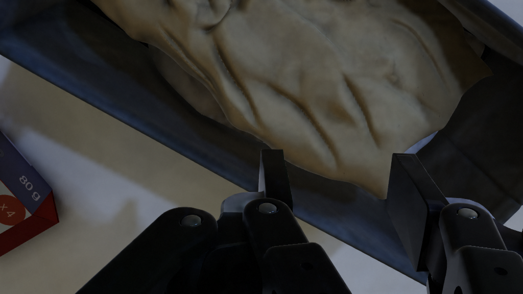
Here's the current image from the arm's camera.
Distance, please: fingertips to the spot at pixel x=397, y=144. [cm]
10.0 cm.

Distance-wise, which is closer to the fingertips: the spot at pixel x=107, y=60 or the spot at pixel x=131, y=8?
The spot at pixel x=131, y=8.

